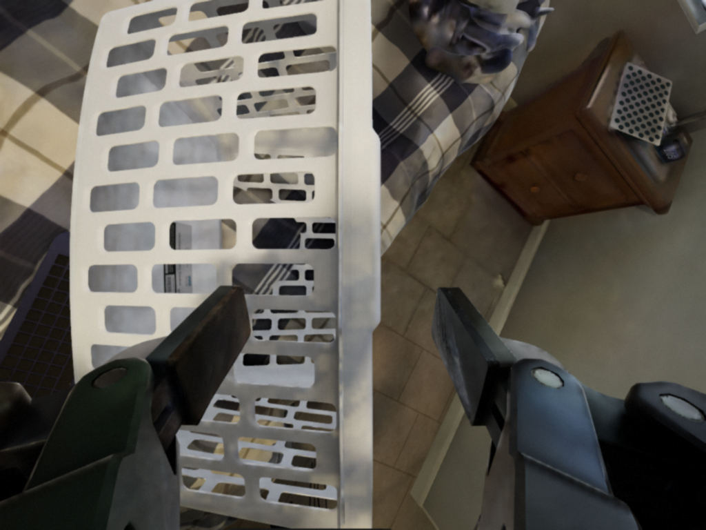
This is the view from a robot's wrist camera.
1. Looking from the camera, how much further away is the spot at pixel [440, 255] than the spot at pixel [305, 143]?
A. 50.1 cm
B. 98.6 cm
B. 98.6 cm
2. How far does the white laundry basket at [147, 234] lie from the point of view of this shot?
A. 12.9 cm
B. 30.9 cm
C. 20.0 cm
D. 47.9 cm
B. 30.9 cm
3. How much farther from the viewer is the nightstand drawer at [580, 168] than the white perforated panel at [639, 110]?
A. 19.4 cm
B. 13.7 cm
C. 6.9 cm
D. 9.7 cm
A. 19.4 cm
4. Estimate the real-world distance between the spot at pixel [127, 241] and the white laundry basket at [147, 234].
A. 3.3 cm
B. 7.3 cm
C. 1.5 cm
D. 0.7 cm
A. 3.3 cm
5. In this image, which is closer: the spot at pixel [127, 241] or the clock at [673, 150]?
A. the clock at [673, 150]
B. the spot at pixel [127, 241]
B. the spot at pixel [127, 241]
